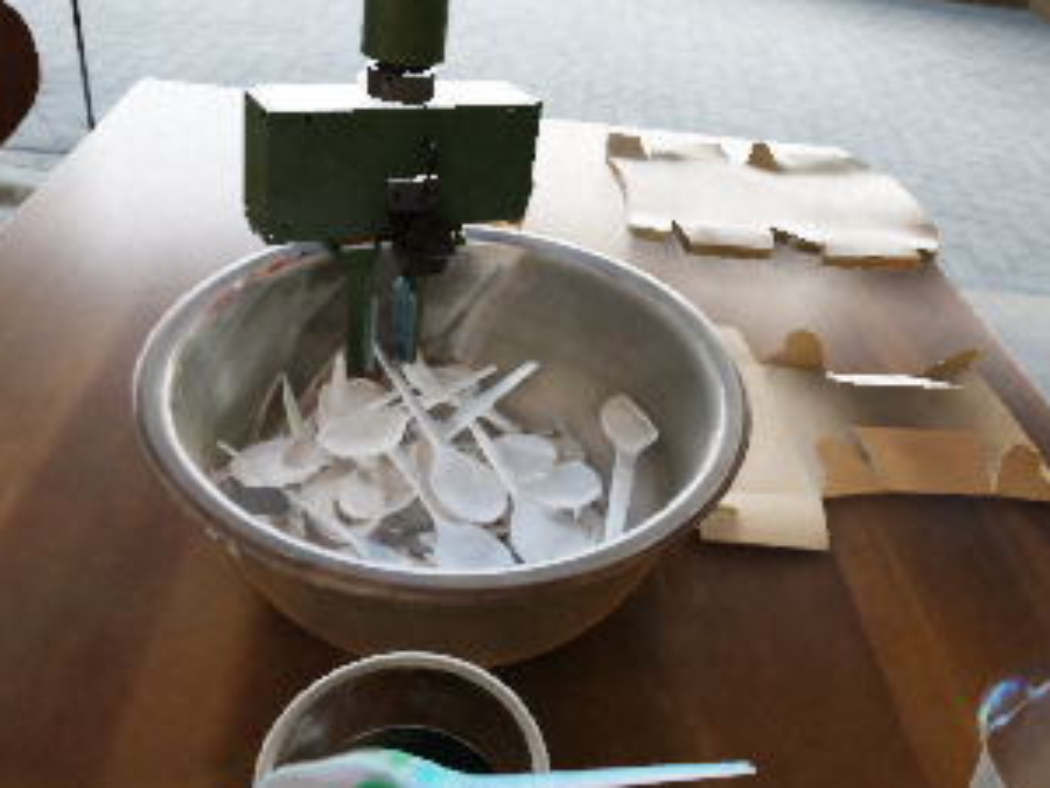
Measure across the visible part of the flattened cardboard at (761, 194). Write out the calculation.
Physical span ≈ 30.6 cm
Edge pixels: (626, 183), (919, 208)
Apparent span = √((919 − 626)² + (208 − 183)²) = 294 px
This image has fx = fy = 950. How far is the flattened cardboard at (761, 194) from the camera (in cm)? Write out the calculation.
Depth = focal length × physical span / apparent span = 950 × 30.6 / 294 = 98.9 cm
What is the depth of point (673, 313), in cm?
55.6
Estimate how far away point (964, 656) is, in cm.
51.9
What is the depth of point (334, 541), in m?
0.464
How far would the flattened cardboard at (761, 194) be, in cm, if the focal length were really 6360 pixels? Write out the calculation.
Depth = focal length × physical span / apparent span = 6360 × 30.6 / 294 = 662.0 cm
